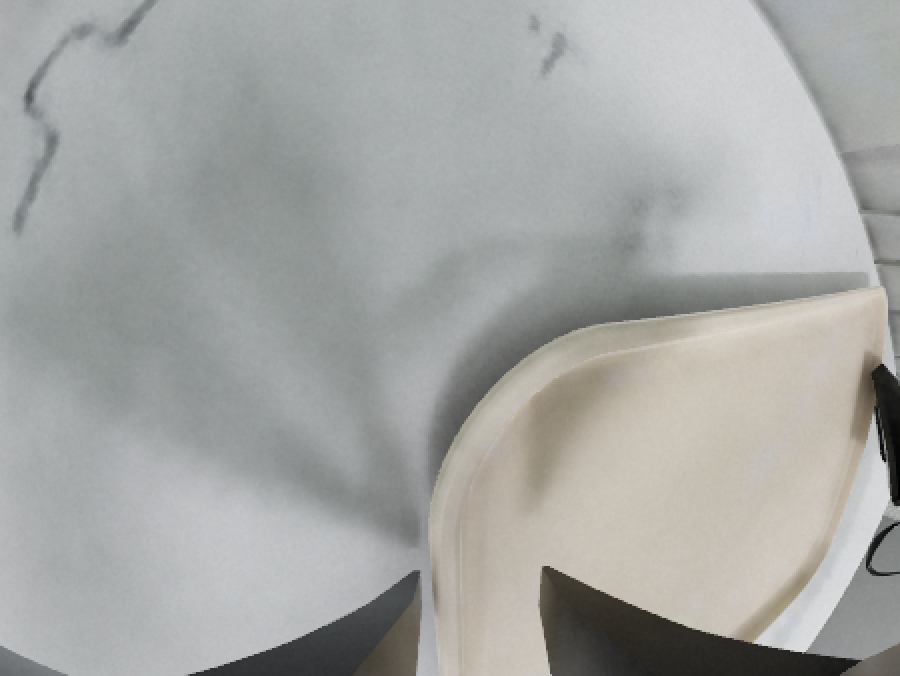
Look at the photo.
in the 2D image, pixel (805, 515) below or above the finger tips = above
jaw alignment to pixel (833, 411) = right by 20 cm, up by 1 cm
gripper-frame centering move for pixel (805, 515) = right by 20 cm, down by 6 cm
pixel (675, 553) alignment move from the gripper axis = right by 7 cm, down by 2 cm
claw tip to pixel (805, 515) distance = 24 cm
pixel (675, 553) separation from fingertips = 9 cm
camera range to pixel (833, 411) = 16 cm
